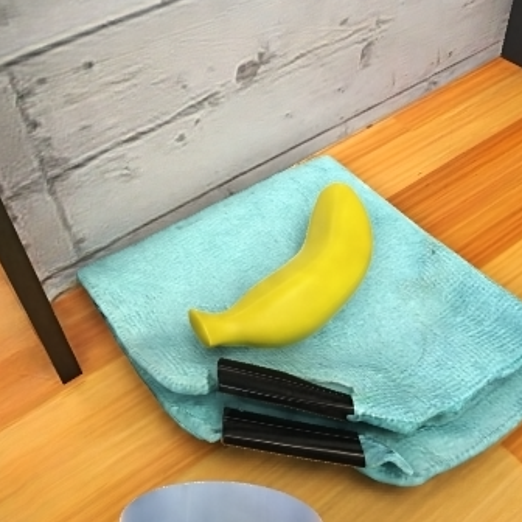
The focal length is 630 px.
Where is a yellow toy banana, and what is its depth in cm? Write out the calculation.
Location: (337, 257)
Edge pixels: (225, 346), (368, 217)
Size in the image = sqrt((368 - 225)^2 + (346 - 217)^2) = 193 px
True size ≈ 8.2 cm
Depth = focal length * true size / size in the image = 630 * 8.2 / 193 = 26.8 cm
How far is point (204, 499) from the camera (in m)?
0.133
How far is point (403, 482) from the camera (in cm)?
21.2
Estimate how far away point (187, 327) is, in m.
0.267
